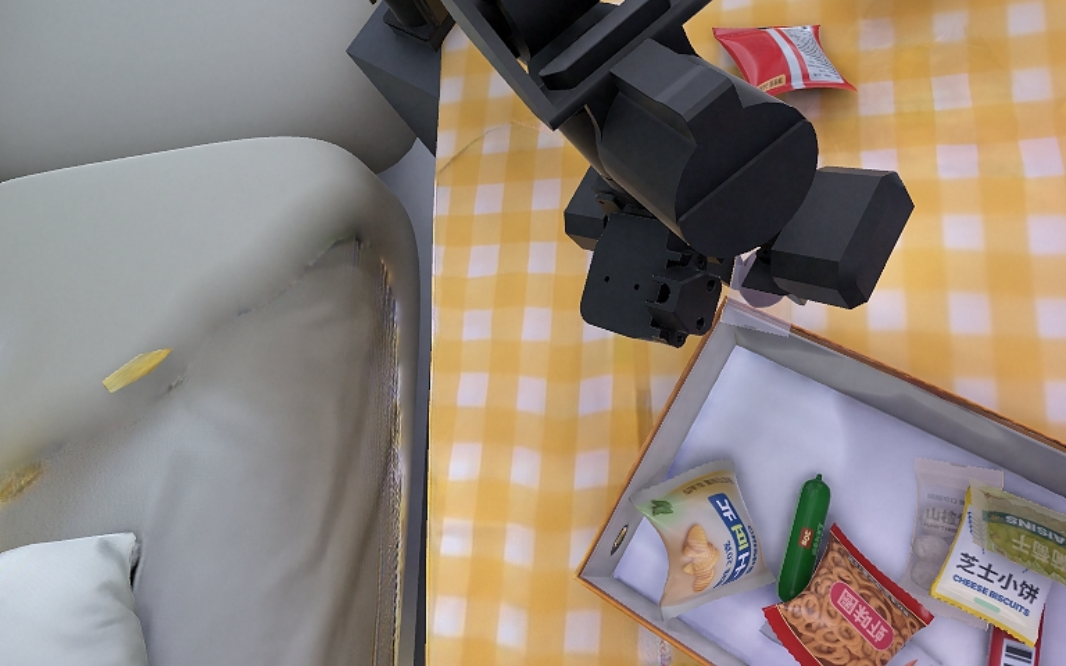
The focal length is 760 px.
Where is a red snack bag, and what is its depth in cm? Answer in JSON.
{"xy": [769, 52], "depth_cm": 61.5}
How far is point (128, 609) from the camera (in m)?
0.645
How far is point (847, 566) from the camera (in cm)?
47.6
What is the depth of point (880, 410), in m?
0.540
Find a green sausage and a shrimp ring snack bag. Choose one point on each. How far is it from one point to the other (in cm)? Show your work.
Green sausage: at (798, 552), depth ~ 51.2 cm
Shrimp ring snack bag: at (847, 583), depth ~ 47.0 cm
Difference in the image plane ~ 1.7 cm
Depth difference = 51.2 - 47.0 = 4.2 cm
Straight-line distance = sqrt(difference in the image plane**2 + depth difference**2) = sqrt(1.7**2 + 4.2**2) = 4.5 cm
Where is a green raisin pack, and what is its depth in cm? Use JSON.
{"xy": [1019, 530], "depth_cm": 45.3}
